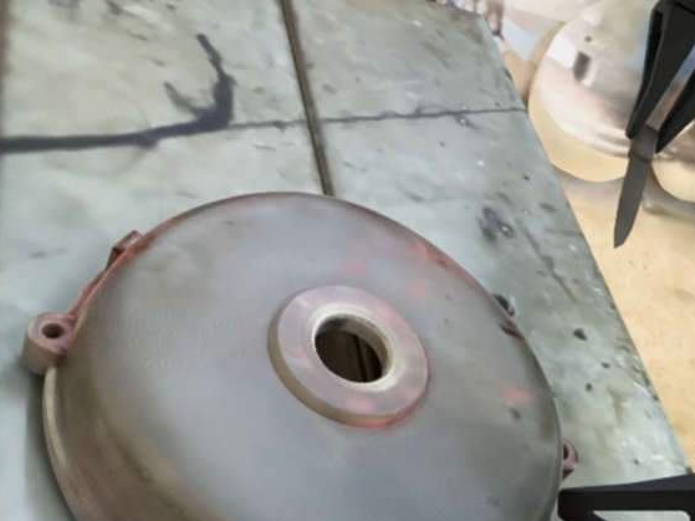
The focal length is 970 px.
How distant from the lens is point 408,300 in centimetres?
45.4

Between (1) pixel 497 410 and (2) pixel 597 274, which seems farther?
(2) pixel 597 274

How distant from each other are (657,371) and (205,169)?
158.3 cm

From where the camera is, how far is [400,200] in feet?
1.95

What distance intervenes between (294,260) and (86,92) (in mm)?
191

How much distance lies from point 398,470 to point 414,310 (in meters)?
0.09

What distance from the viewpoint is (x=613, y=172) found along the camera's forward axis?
2.20m

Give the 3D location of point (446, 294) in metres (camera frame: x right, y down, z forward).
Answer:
(0.048, 0.016, 0.469)

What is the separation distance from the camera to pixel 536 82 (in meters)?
2.23

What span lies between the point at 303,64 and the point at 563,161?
5.319ft

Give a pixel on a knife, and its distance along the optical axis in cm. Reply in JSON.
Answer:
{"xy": [644, 158], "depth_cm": 54.0}

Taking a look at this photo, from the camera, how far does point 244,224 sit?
1.485 ft

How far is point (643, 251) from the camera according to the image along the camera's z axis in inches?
87.38

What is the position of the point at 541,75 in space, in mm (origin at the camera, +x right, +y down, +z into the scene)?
(448, -427, 2240)

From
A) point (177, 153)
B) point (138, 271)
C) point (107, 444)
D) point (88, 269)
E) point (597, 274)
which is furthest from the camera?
point (597, 274)

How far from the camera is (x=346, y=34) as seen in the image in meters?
0.71

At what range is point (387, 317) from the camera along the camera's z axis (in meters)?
0.43

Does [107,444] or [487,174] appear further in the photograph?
[487,174]
